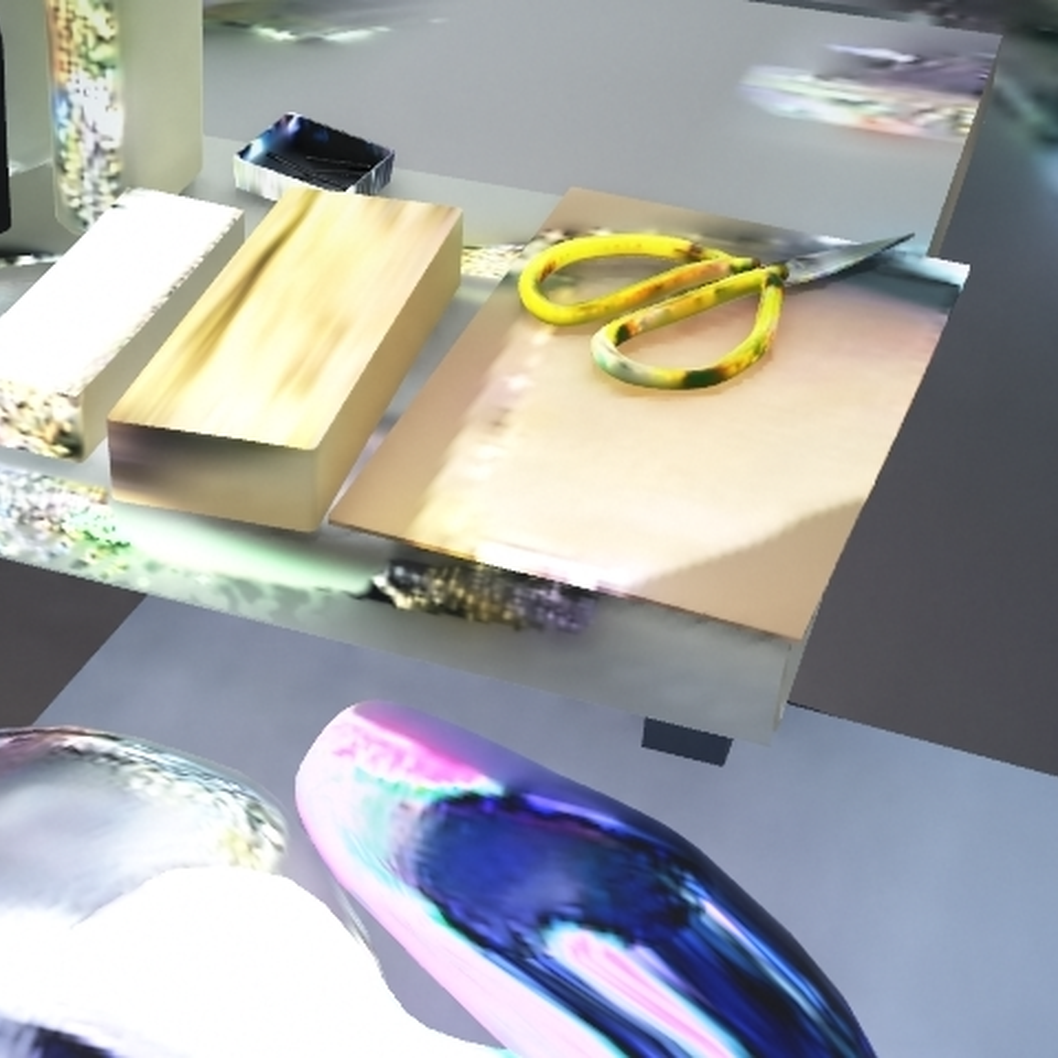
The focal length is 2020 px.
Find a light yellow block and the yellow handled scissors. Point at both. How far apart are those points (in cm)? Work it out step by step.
Light yellow block: at (347, 318), depth ≈ 71.5 cm
Yellow handled scissors: at (605, 347), depth ≈ 73.6 cm
Difference in the image plane ≈ 9.4 cm
Depth difference = 73.6 - 71.5 = 2.1 cm
Total distance = √(difference in the image plane² + depth difference²) = √(9.4² + 2.1²) = 9.6 cm
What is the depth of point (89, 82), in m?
0.789
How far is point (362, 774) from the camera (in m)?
0.685
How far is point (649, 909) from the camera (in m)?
0.644
